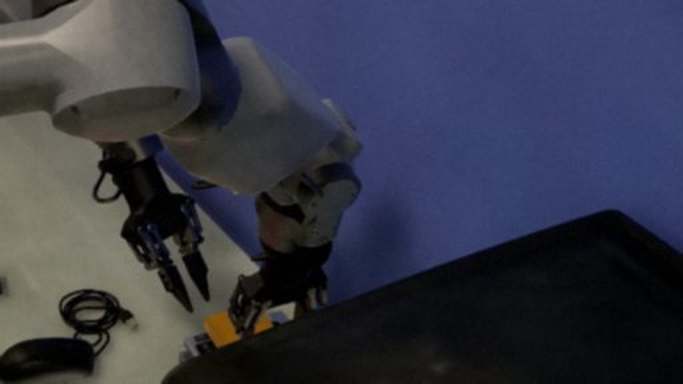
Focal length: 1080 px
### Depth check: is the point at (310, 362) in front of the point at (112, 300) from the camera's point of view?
yes

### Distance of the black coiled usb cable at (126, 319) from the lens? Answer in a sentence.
It's 1.35 m away.

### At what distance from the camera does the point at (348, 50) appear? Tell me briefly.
Close to 1.14 m.

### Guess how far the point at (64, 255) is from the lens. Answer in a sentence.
Its depth is about 1.49 m.

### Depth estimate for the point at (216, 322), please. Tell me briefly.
Roughly 1.28 m from the viewpoint.

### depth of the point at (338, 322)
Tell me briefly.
Approximately 0.70 m.

